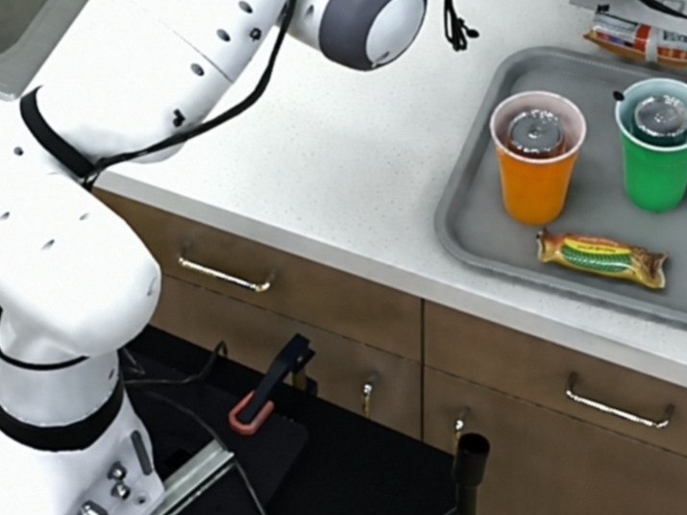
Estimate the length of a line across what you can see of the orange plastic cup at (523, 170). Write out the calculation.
Real span ≈ 13.2 cm
Edges: (510, 214), (549, 92)
Apparent span = sqrt((549 - 510)^2 + (214 - 92)^2) = 128 px
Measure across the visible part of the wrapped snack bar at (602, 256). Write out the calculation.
Real span ≈ 12.2 cm
Edges: (538, 242), (661, 270)
Apparent span = sqrt((661 - 538)^2 + (270 - 242)^2) = 126 px
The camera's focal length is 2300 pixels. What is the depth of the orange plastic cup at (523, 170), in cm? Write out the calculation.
Depth = focal length * real span / apparent span = 2300 * 13.2 / 128 = 237.2 cm
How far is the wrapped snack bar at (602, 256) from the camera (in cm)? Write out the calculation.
Depth = focal length * real span / apparent span = 2300 * 12.2 / 126 = 222.7 cm
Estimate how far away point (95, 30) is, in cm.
250.8
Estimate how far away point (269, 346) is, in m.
2.538
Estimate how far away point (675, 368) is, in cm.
218.8
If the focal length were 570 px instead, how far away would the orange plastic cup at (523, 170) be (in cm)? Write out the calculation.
Depth = focal length * real span / apparent span = 570 * 13.2 / 128 = 58.8 cm
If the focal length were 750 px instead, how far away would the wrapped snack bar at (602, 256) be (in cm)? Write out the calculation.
Depth = focal length * real span / apparent span = 750 * 12.2 / 126 = 72.6 cm
